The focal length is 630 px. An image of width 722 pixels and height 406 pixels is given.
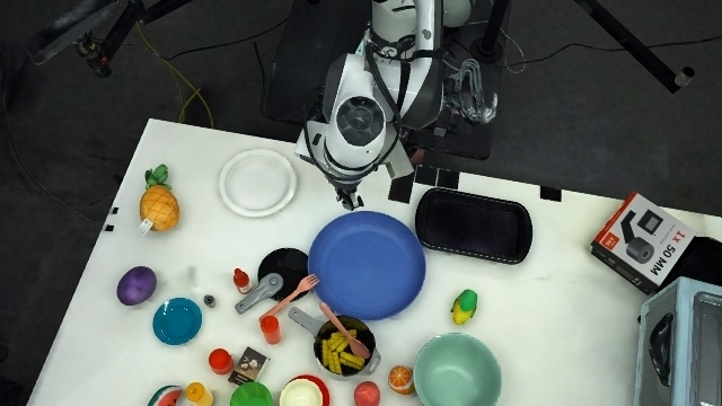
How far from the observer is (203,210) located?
1.421 metres

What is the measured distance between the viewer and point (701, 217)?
4.781 feet

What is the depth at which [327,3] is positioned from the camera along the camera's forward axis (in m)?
1.765

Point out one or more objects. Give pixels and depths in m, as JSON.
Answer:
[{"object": "purple toy eggplant", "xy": [144, 284], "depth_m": 1.281}, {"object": "light blue toaster oven", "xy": [671, 331], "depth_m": 1.136}, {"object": "reddish-brown utensil", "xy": [357, 350], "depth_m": 1.273}, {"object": "black pan", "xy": [279, 277], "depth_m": 1.332}, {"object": "round teal disc", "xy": [187, 318], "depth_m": 1.305}, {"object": "light green bowl", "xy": [460, 382], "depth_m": 1.257}]

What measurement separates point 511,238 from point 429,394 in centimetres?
39.8

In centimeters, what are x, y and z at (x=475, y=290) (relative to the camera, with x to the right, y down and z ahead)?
(24.5, 18.7, 135.7)

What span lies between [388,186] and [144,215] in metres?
0.538

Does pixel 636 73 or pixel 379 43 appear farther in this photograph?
pixel 636 73

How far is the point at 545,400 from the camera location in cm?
125.7

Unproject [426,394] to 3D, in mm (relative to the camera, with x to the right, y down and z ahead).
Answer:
(128, 371, 1231)

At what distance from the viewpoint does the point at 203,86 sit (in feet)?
8.275

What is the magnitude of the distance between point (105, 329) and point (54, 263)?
101.9 centimetres

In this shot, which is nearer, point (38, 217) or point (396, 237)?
point (396, 237)

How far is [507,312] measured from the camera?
4.385 feet

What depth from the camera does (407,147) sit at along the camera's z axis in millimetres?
1607

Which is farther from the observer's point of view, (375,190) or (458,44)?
(458,44)

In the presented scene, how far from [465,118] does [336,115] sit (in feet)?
2.488

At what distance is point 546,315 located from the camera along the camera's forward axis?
4.387 feet
